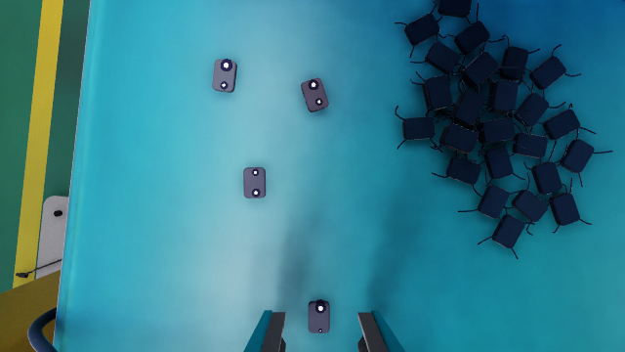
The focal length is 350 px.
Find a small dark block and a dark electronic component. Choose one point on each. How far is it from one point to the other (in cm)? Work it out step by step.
Small dark block: at (317, 327), depth ≈ 20.9 cm
Dark electronic component: at (498, 199), depth ≈ 20.9 cm
Difference in the image plane ≈ 13.3 cm
Depth difference = 20.9 - 20.9 = 0.0 cm
Straight-line distance = √(difference in the image plane² + depth difference²) = √(13.3² + 0.0²) = 13.3 cm
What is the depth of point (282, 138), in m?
0.212
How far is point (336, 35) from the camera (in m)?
0.211
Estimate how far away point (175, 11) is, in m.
0.210
